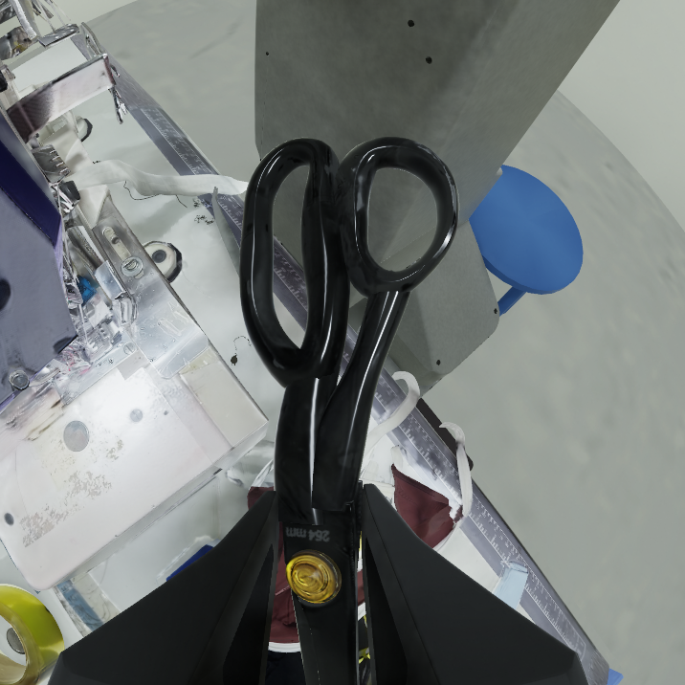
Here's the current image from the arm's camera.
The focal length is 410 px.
Need the left-right offset of the black scissors located at (301, 452) wrt the fingertips.
Left by 0.5 centimeters.
how much left or right till im lined up with the surface at (102, 188)
Left by 15.5 centimeters.
What forward distance along the gripper's pointing direction separates the fingertips from the black scissors located at (301, 452)?
Approx. 0.5 centimeters.
In the tool frame, what's the up-or-down component of the offset to the black scissors located at (301, 452) from the tool axis?
Up by 1.4 centimeters.
With depth held fixed, what translation aligns the gripper with the surface at (431, 506)?
Right by 8.6 centimeters; down by 15.5 centimeters.
Say whether the surface at (276, 25) is left of the gripper.
Yes.
